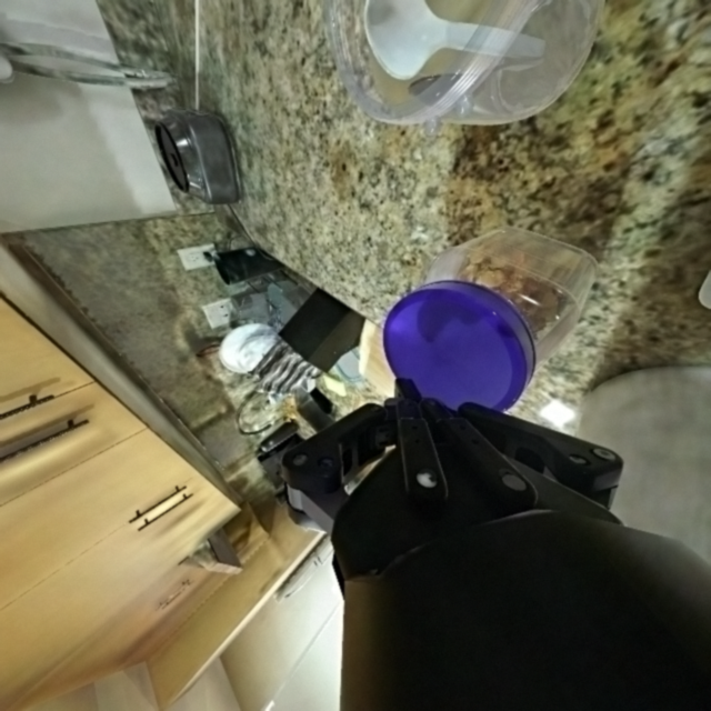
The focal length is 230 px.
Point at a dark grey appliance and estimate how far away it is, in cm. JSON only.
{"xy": [202, 143], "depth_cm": 48.2}
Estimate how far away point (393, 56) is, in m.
0.14
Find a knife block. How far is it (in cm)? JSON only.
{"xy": [326, 338], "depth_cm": 53.8}
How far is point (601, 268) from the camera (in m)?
0.21
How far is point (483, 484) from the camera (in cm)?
7.3
